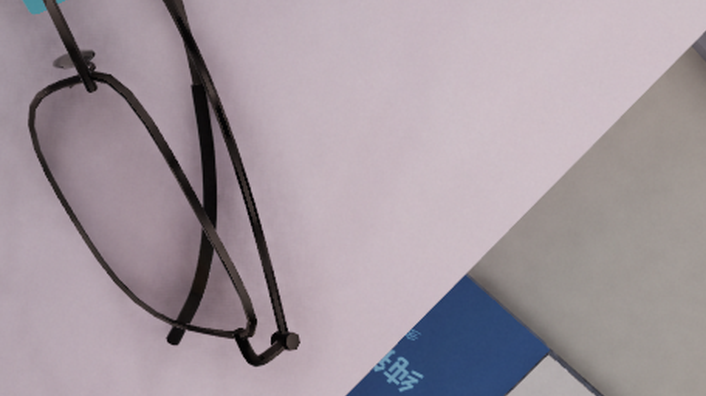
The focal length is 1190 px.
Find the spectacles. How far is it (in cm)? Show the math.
Location: (82, 133)
Endpoints: (27, 113), (191, 31)
Span in the image = √((191 − 27)² + (113 − 31)²) = 183 px
Real span ≈ 3.0 cm
Depth = focal length × real span ÷ span in the image = 1190 × 3.0 ÷ 183 = 19.5 cm
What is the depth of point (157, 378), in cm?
22.6
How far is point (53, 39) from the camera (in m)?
0.201
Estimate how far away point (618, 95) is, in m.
0.223
